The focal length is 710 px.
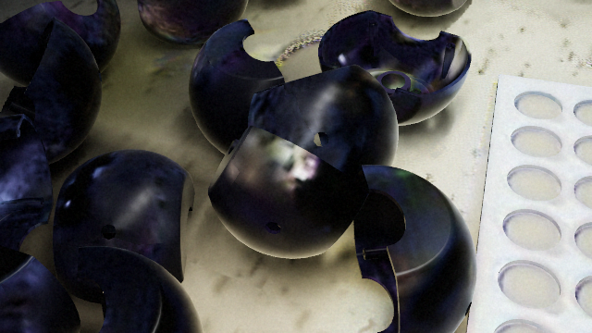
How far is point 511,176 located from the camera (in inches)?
14.59

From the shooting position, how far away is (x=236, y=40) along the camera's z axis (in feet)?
1.227

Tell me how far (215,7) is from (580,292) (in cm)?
27.5

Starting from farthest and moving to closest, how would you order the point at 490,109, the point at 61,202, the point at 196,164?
the point at 490,109, the point at 196,164, the point at 61,202

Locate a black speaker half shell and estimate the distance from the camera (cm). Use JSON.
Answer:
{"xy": [263, 195], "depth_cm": 28.4}

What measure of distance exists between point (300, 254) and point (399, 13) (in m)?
0.261

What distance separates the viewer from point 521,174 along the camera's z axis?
1.219ft

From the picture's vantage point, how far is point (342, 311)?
315mm

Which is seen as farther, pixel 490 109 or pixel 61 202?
pixel 490 109

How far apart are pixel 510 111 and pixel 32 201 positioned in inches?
10.49

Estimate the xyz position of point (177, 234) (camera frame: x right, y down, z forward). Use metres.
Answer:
(-0.054, 0.031, 0.319)

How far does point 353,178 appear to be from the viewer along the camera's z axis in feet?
1.070

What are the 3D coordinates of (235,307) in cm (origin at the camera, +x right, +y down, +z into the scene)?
(-2.7, 6.3, 31.7)

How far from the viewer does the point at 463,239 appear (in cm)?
27.4

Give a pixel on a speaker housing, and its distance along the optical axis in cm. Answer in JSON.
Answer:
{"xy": [60, 109], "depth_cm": 35.0}

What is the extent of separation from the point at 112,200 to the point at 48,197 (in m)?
0.070

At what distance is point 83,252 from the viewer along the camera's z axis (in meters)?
0.264

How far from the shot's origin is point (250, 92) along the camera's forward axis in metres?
0.348

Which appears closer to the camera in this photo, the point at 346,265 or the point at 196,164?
the point at 346,265
